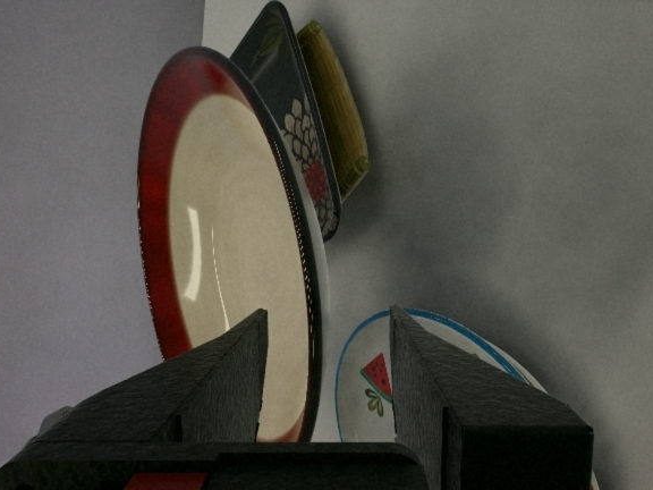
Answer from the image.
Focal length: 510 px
Taking the surface at (420, 318) as the reference, the surface at (311, 69) is farther away by 98 millimetres.
From the camera's viewpoint, the farther of the surface at (535, 14) and the surface at (424, 112) is the surface at (424, 112).
Of the surface at (457, 6) and the surface at (416, 424), the one nearer the lens is the surface at (416, 424).
The depth of the surface at (518, 387) is 91 millimetres.
The real-world distance between the surface at (416, 424) and the surface at (424, 112) is approximately 270 millimetres.
